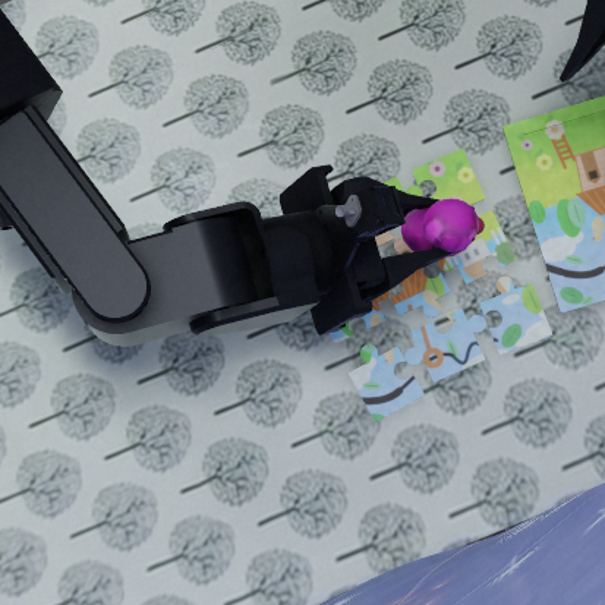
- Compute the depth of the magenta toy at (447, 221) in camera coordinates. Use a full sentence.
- Along the camera's viewing axis, the magenta toy at (447, 221) is 1065 mm out.
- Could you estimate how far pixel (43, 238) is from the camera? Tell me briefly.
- The depth of pixel (43, 238) is 982 mm.
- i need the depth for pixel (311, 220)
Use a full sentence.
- From the look of it, pixel (311, 220) is 1035 mm from the camera.
